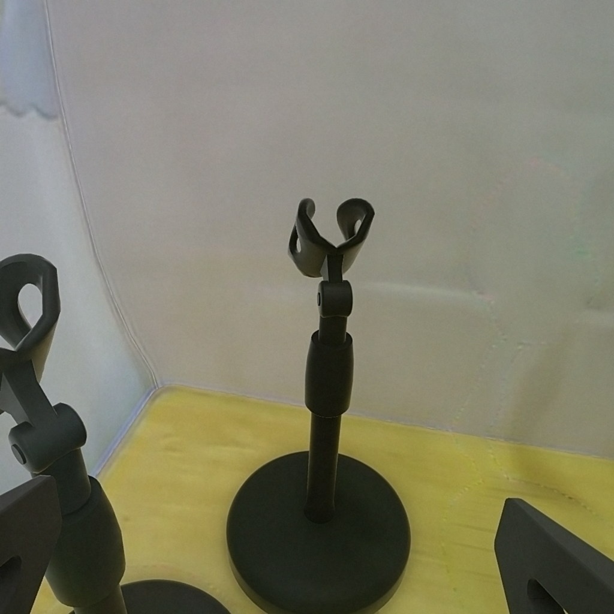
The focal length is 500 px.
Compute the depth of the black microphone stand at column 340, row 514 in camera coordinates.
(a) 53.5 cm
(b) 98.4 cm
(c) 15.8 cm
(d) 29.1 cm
d

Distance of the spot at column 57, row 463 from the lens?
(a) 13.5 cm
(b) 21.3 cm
a

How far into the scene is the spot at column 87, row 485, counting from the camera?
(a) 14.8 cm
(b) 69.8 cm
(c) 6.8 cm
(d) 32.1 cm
a

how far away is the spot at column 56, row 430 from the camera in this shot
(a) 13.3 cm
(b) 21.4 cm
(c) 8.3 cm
a

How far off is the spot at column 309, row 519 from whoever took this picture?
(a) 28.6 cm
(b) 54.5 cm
a

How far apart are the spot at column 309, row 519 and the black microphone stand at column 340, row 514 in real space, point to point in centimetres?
1.9 cm

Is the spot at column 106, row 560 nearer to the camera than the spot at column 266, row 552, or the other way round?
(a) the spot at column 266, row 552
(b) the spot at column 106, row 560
b

